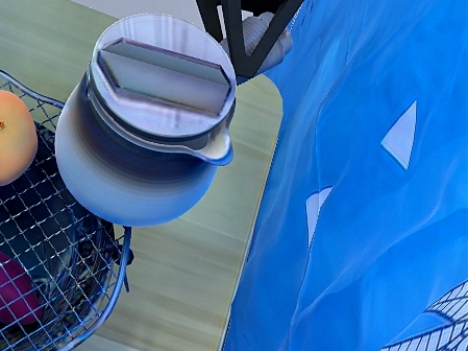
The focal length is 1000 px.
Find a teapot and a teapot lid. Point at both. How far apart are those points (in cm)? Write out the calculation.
Teapot: at (107, 181), depth ≈ 67.4 cm
Teapot lid: at (140, 63), depth ≈ 65.7 cm
Difference across the image ≈ 8.0 cm
Depth difference = 67.4 − 65.7 = 1.7 cm
Straight-line distance = √(difference across the image² + depth difference²) = √(8.0² + 1.7²) = 8.2 cm
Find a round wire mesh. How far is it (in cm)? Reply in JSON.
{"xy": [118, 289], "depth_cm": 76.7}
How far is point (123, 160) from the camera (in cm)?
65.5
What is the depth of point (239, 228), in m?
1.009
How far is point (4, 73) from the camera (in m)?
0.814
